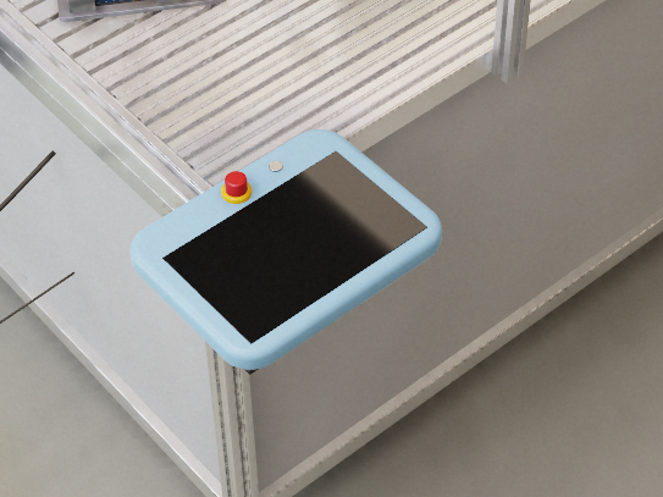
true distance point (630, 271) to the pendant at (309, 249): 1.2 metres.
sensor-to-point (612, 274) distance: 2.9 metres.
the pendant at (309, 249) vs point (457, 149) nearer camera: The pendant at (309, 249).
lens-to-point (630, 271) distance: 2.9 metres.
